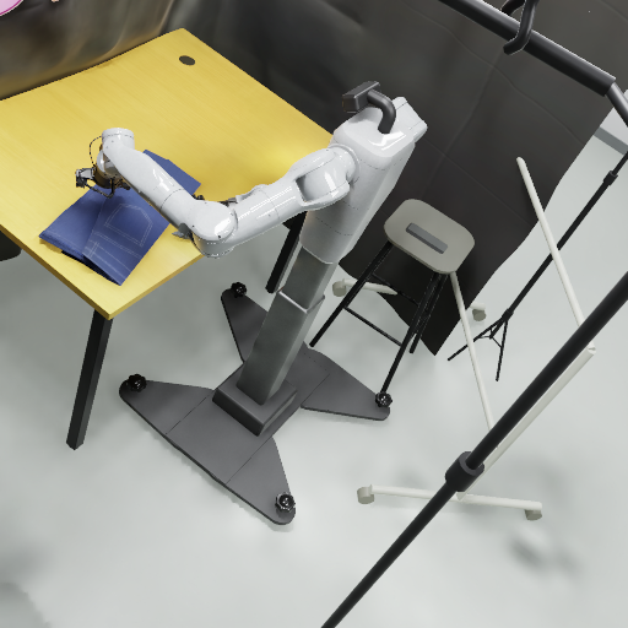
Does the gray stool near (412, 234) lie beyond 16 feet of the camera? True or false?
False.
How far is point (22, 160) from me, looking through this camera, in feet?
7.7 feet.
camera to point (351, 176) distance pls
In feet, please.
6.7 feet.
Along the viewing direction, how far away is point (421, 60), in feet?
9.9 feet.
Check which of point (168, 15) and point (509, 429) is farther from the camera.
Point (168, 15).
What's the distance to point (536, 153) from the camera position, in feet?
9.3 feet.
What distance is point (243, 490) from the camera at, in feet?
8.8 feet.
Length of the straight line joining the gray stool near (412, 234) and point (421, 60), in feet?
2.2 feet.
